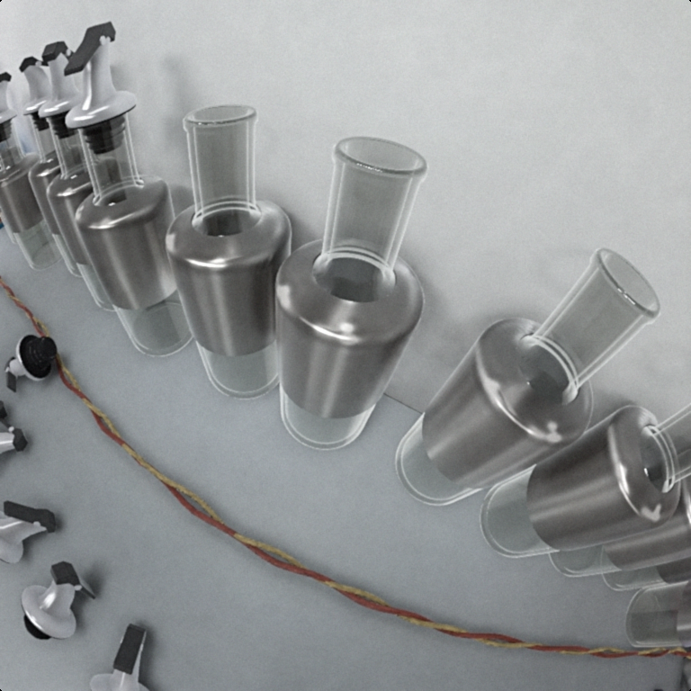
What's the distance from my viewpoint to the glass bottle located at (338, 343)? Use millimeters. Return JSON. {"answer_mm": 101}
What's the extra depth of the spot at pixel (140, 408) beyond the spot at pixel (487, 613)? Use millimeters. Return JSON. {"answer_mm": 44}
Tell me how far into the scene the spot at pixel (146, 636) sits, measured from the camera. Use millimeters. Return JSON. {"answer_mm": 105}
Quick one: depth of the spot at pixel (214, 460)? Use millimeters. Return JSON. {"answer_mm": 173}
